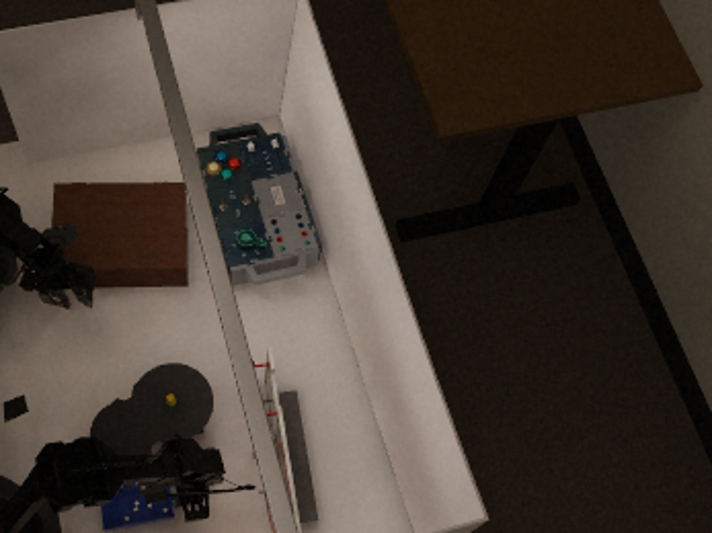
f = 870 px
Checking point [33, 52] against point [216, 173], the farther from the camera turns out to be point [216, 173].
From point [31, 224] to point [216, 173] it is 0.44 metres.
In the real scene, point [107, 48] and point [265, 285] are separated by 0.60 metres, point to point.
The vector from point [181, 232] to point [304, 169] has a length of 0.33 metres.
